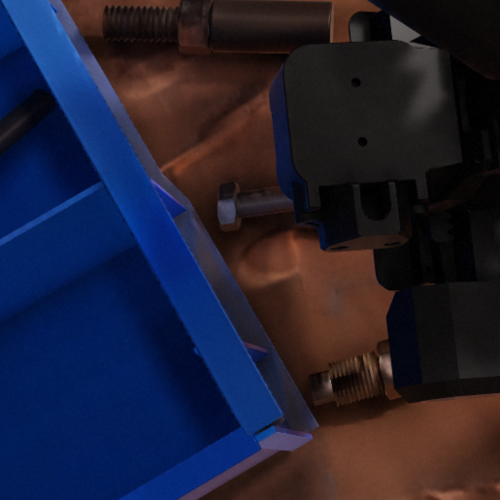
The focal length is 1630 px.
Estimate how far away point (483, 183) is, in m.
0.554
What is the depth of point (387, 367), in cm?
65.8
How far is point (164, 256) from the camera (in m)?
0.550
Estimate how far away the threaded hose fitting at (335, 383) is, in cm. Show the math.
Real size ≈ 2.9 cm
Edges: (310, 390), (379, 372)
Size in pixels = √((379 − 310)² + (390 − 372)²) = 71 px
Distance = focal length × real size ÷ size in pixels = 1630 × 2.9 ÷ 71 = 66.6 cm
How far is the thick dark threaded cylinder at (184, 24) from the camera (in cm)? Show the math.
Real size ≈ 9.8 cm
Edges: (101, 24), (333, 24)
Size in pixels = 333 − 101 = 232 px
Distance = focal length × real size ÷ size in pixels = 1630 × 9.8 ÷ 232 = 68.9 cm
